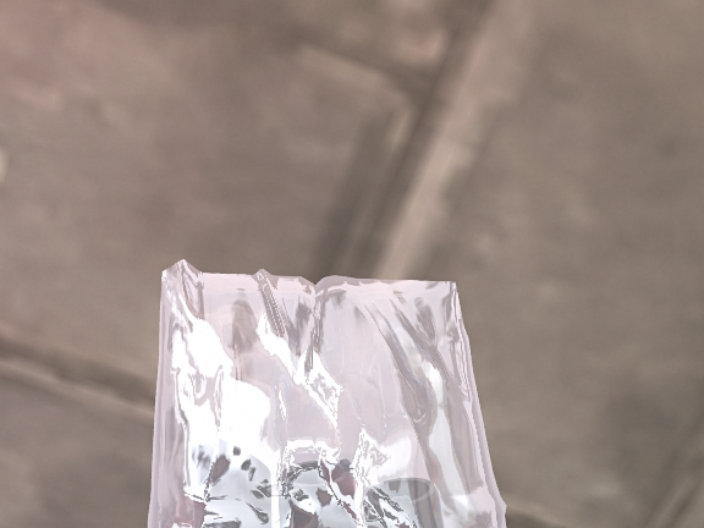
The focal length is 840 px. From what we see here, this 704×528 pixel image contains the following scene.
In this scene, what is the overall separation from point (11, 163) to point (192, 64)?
48 millimetres

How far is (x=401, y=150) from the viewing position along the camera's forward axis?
187mm

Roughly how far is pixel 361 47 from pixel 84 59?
6.0 centimetres

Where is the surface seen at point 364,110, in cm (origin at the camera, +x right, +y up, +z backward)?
(0.3, 3.4, -18.4)

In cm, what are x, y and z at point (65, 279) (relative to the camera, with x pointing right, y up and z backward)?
(-6.9, -0.4, -20.2)

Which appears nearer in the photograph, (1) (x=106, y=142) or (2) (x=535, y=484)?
(1) (x=106, y=142)

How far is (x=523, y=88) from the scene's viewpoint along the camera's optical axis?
18.1 centimetres

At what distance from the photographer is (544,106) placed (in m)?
0.183

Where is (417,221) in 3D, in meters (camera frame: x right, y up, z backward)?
(0.015, 0.010, -0.194)

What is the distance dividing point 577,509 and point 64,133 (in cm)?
16.0

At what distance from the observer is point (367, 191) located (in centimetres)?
19.1

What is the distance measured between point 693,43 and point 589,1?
24mm

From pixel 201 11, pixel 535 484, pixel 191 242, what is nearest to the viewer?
pixel 201 11

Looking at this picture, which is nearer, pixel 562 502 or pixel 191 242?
pixel 191 242

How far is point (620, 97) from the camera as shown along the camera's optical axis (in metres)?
0.181

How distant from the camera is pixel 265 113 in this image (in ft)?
0.606

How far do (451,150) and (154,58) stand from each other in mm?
68

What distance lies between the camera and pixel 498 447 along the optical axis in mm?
217

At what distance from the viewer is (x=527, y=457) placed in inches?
8.58

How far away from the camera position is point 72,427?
21.8 centimetres

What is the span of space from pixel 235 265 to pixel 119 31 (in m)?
0.058

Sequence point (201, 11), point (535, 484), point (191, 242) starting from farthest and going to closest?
point (535, 484) > point (191, 242) > point (201, 11)
